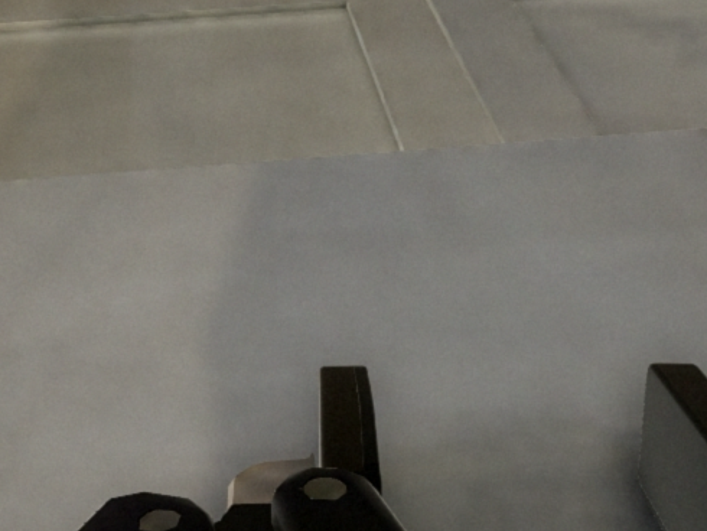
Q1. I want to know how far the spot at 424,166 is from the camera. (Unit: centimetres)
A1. 24.9 centimetres

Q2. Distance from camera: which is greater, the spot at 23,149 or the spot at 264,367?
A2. the spot at 23,149

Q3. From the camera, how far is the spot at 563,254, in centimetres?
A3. 22.2 centimetres

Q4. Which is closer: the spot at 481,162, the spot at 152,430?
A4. the spot at 152,430

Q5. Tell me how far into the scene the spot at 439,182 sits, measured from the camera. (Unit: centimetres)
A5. 24.4 centimetres

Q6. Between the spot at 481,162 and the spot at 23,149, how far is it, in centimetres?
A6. 44.3 centimetres

